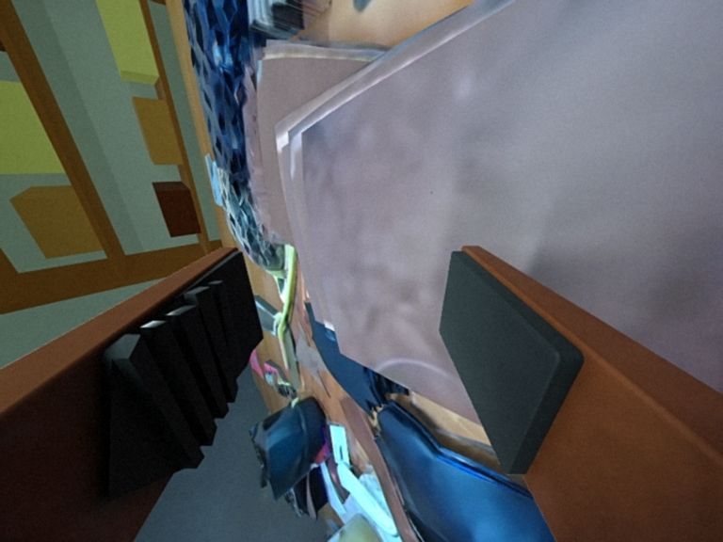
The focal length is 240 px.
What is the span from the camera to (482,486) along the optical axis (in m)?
0.167

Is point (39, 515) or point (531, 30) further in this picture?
point (531, 30)

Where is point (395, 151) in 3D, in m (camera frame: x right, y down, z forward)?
(0.015, -0.053, 0.107)

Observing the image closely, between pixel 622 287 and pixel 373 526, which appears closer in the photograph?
pixel 622 287

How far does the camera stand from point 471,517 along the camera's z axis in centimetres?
17.5

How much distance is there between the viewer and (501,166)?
77 mm

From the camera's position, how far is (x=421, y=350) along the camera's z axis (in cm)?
12.8

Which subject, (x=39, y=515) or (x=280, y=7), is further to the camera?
(x=280, y=7)

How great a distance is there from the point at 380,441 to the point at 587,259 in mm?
305

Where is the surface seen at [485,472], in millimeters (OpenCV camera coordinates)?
(90, 146, 174)

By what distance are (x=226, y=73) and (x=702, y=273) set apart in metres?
0.380

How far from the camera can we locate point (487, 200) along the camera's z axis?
0.083 m

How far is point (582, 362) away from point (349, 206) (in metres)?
0.129

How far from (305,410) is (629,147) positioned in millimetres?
555

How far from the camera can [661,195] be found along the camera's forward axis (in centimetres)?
5.4

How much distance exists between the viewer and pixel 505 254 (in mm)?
83

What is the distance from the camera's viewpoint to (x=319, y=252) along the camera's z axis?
18.5 cm
